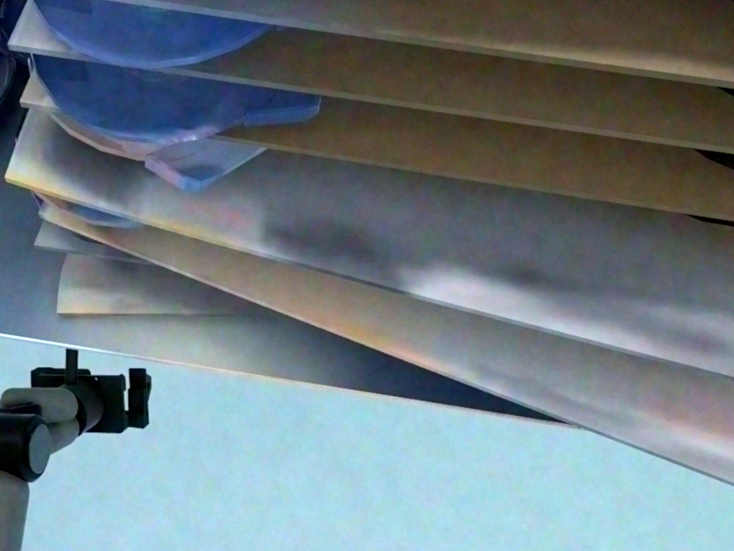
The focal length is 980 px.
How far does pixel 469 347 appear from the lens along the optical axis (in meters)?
0.47

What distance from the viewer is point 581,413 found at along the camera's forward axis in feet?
1.51

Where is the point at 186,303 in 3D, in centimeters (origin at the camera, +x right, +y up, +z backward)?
(-10.1, -1.6, -54.7)

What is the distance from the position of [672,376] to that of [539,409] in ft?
0.22

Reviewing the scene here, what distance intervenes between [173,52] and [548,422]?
281 millimetres

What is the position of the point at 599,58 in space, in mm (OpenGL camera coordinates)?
(86, 80, -367)

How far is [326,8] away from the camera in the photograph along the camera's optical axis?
36.9 cm

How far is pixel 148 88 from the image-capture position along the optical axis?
17.01 inches

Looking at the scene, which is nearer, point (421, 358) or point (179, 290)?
point (421, 358)

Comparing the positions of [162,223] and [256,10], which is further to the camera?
[162,223]

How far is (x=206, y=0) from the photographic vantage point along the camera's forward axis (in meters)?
0.37

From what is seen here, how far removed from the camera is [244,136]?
42.9cm

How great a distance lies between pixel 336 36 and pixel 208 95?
6.6 cm

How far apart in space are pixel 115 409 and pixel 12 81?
56.3cm

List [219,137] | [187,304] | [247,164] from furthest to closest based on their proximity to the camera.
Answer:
[187,304], [247,164], [219,137]

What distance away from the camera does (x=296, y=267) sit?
0.48 metres

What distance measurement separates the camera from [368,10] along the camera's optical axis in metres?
0.37

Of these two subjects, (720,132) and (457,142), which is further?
(457,142)

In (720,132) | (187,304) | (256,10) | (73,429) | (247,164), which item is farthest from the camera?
(73,429)

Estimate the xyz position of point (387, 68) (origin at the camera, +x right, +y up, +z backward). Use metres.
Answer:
(0.008, 0.086, -0.406)

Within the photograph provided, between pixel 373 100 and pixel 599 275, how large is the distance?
5.31 inches

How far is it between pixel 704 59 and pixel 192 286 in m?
0.30

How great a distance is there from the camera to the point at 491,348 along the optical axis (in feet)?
1.55
